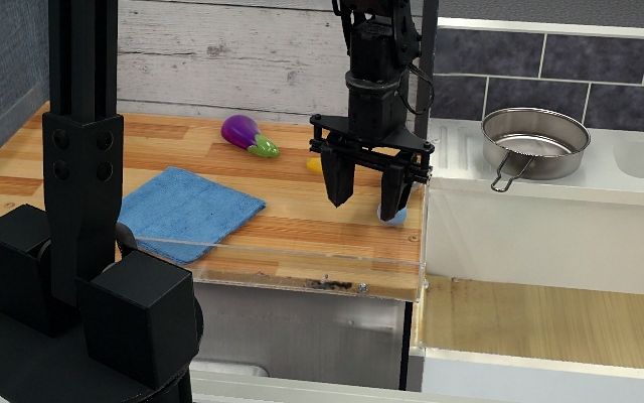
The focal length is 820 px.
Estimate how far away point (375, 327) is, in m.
0.648
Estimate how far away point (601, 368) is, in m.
0.697
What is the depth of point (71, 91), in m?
0.339
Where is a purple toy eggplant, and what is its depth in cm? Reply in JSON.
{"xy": [251, 141], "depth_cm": 76.7}
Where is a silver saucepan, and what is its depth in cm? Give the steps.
Location: (552, 149)
Edge pixels: (483, 155), (587, 130)
Size in the image = sqrt((587 - 483)**2 + (155 - 130)**2) = 107 px
Actual size ~ 9.8 cm
Distance = focal length * actual size / size in the image = 820 * 9.8 / 107 = 75.1 cm
